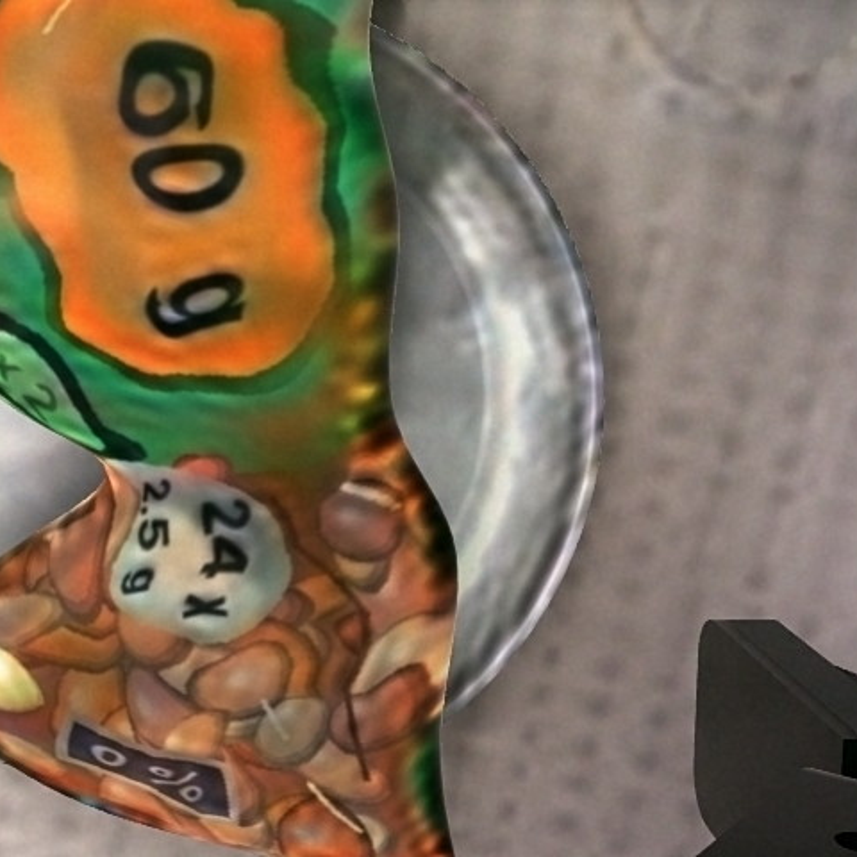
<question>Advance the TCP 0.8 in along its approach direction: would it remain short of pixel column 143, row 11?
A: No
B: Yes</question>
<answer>B</answer>
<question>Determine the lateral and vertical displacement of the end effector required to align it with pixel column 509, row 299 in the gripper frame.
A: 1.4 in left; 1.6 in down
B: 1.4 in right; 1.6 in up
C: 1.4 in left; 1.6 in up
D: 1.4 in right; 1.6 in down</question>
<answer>B</answer>
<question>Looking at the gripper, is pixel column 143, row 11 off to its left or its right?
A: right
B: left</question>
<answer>B</answer>
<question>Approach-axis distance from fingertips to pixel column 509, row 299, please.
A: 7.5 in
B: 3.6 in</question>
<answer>B</answer>
